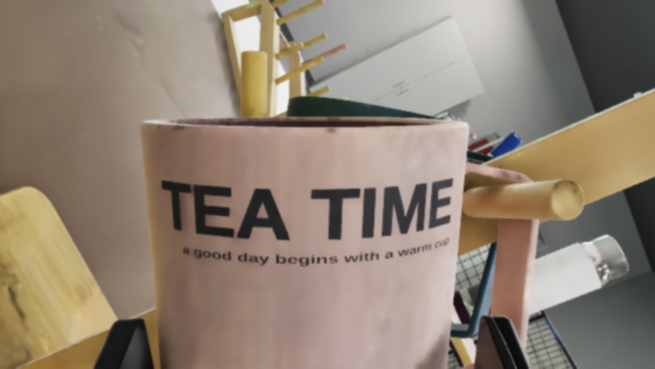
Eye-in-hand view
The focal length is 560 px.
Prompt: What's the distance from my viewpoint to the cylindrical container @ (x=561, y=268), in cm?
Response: about 66.8 centimetres

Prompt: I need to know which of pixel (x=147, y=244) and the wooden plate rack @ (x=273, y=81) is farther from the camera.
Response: the wooden plate rack @ (x=273, y=81)

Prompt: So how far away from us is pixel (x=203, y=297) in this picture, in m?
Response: about 0.124 metres

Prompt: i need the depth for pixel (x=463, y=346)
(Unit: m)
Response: about 0.594 metres

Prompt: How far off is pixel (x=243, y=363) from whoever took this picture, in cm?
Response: about 12.3 centimetres

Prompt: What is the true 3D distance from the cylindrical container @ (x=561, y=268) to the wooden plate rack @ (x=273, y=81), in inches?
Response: about 17.1 inches

